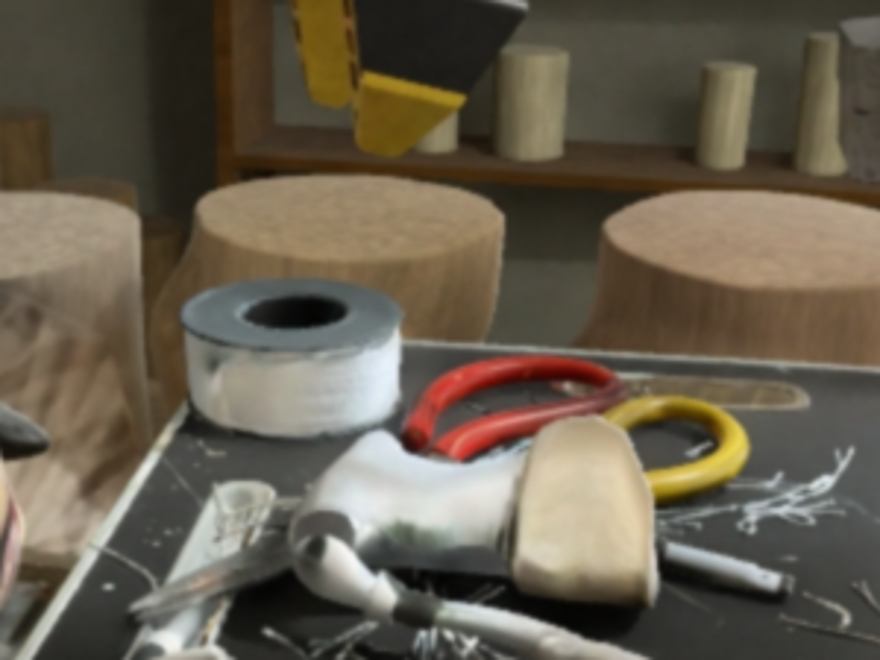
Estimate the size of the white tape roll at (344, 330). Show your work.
Actual size ≈ 8.1 cm
Edges: (188, 359), (398, 359)
Size in the image = 398 − 188 = 210 px
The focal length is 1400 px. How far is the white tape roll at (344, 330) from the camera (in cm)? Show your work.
Distance from the camera = focal length × actual size ÷ size in the image = 1400 × 8.1 ÷ 210 = 54.0 cm
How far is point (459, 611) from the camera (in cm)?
38.3
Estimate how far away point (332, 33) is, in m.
0.56
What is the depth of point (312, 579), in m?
0.39
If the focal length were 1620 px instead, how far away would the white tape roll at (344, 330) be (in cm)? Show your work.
Distance from the camera = focal length × actual size ÷ size in the image = 1620 × 8.1 ÷ 210 = 62.5 cm
